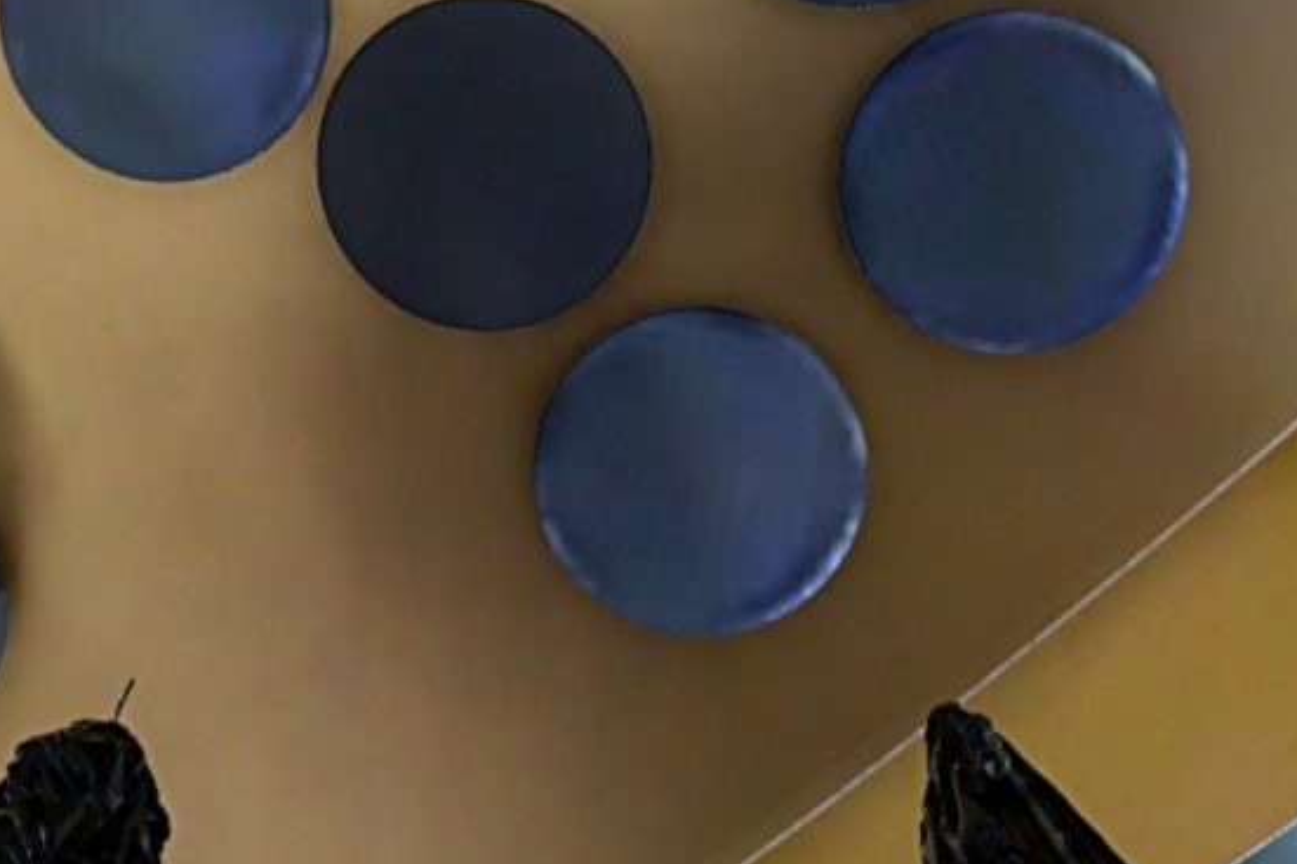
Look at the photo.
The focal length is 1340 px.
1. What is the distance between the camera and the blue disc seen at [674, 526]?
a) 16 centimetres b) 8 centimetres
a
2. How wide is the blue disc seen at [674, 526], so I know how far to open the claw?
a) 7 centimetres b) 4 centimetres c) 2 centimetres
b
